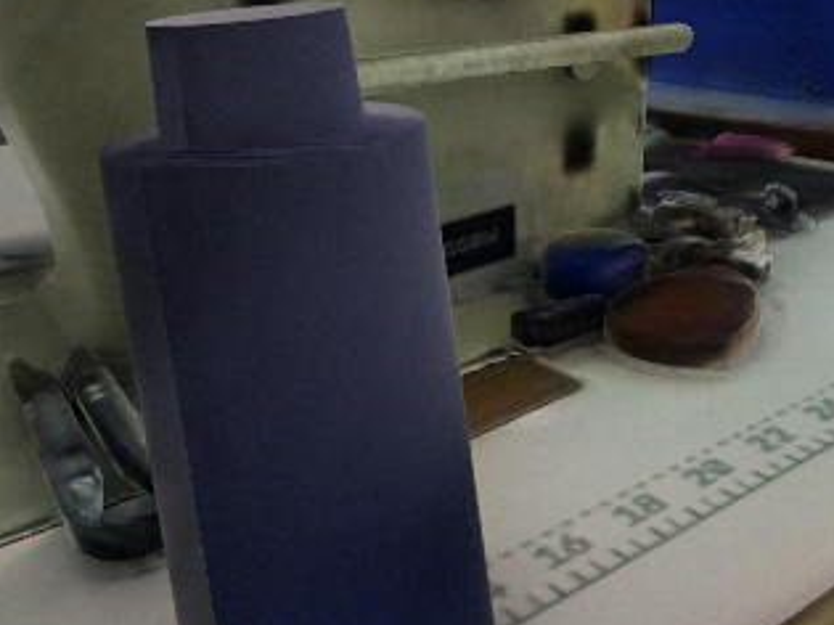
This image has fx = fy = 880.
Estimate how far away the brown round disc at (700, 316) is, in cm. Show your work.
True size ≈ 4.0 cm
Edge pixels: (604, 316), (762, 316)
Size in the image = 762 − 604 = 158 px
Distance = focal length × true size / size in the image = 880 × 4.0 / 158 = 22.3 cm
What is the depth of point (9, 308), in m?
0.304
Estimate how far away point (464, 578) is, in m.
0.119
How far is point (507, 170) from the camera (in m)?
0.273
